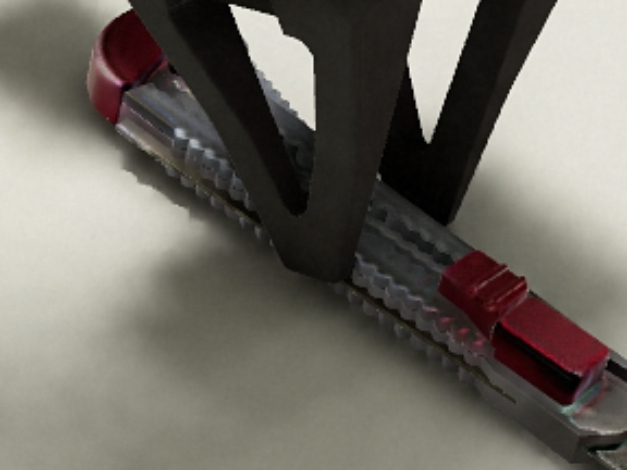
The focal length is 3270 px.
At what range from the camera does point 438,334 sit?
0.630 meters

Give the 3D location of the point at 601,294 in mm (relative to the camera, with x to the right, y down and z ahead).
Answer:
(58, 12, 663)

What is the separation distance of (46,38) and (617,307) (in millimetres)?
137

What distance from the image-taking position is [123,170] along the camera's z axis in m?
0.666

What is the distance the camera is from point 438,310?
0.630 meters

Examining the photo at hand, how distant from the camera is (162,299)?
2.088 ft

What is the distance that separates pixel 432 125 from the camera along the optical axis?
0.698 m

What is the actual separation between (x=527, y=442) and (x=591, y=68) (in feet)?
0.429

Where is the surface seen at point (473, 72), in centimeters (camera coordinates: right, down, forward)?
(3.1, -3.2, 64.3)

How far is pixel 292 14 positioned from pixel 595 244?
11.1cm

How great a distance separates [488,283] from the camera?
63.2cm

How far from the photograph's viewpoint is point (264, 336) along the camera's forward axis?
2.078 ft

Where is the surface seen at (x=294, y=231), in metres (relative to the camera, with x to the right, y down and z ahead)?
(-0.004, -0.001, 0.639)

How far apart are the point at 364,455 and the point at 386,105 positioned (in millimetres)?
65

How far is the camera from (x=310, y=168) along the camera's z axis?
662 mm

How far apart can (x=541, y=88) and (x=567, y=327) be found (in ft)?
0.336

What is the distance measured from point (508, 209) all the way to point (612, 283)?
0.095 feet

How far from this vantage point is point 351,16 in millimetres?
583
